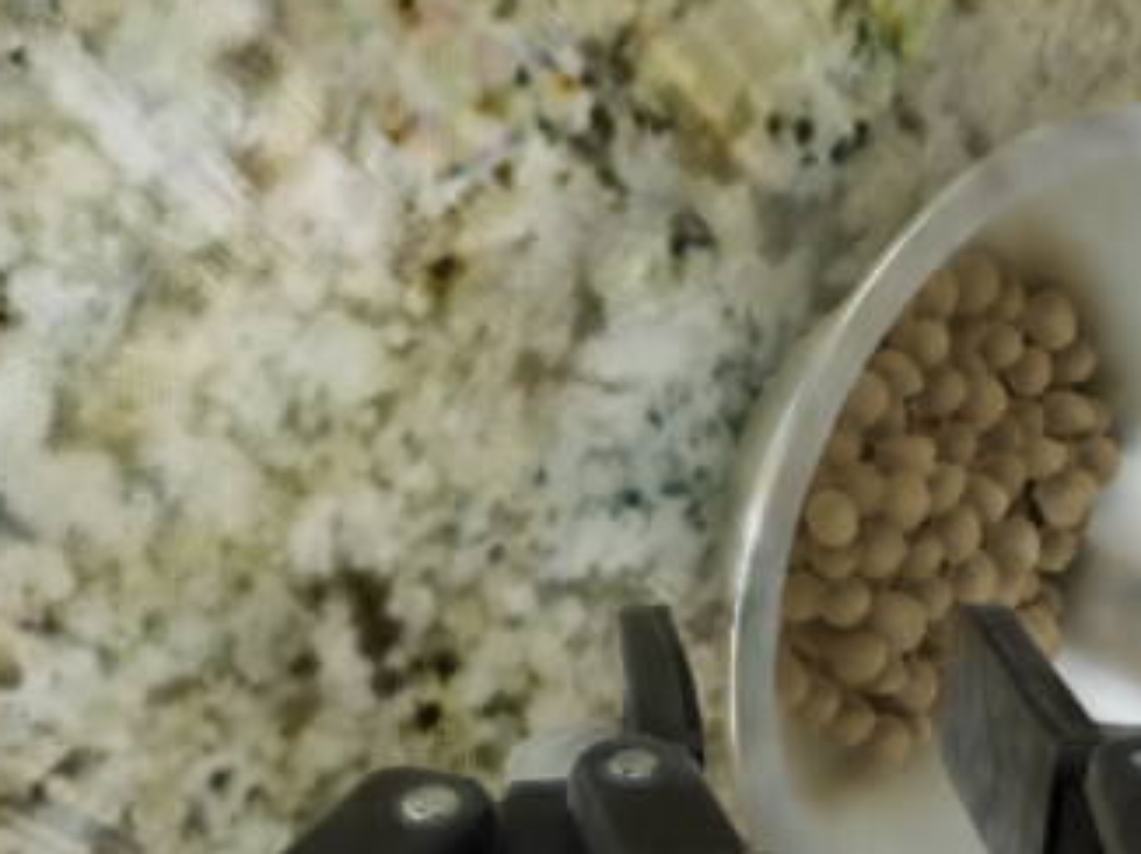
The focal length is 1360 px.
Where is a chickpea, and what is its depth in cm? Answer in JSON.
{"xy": [887, 705], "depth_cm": 24.5}
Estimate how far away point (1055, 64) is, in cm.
24.7
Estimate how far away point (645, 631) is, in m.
0.156
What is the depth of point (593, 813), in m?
0.115
